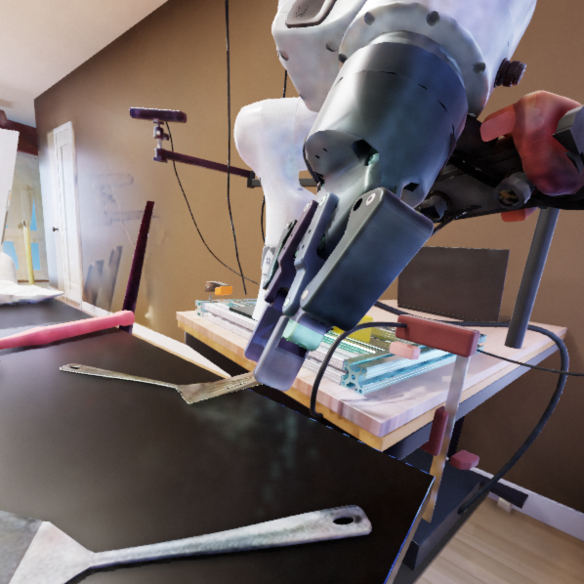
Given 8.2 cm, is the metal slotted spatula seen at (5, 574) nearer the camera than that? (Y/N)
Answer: N
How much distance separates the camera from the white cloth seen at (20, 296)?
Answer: 66.2 cm
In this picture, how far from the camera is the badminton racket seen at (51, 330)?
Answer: 43.2 cm
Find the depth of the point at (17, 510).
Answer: 16.2 cm
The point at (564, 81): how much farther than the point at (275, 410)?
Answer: 81.4 cm
